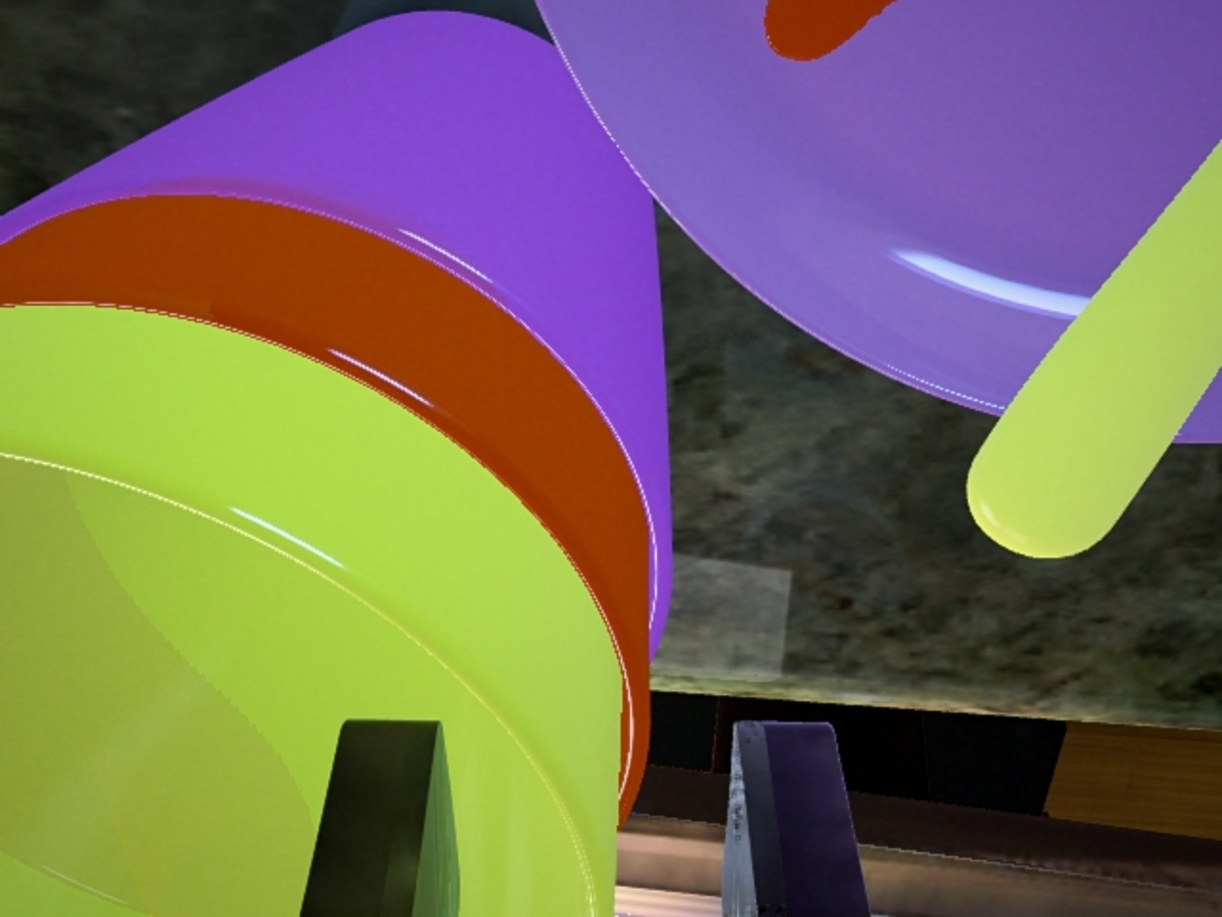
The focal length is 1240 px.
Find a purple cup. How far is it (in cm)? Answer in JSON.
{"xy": [434, 123], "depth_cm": 12.0}
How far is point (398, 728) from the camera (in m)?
0.088
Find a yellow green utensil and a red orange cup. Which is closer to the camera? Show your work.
Yellow green utensil: at (1095, 438), depth ~ 16.2 cm
Red orange cup: at (457, 373), depth ~ 9.0 cm
Comparison: 9.0 < 16.2
Answer: red orange cup
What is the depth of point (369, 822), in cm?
8.1
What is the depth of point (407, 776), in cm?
8.5
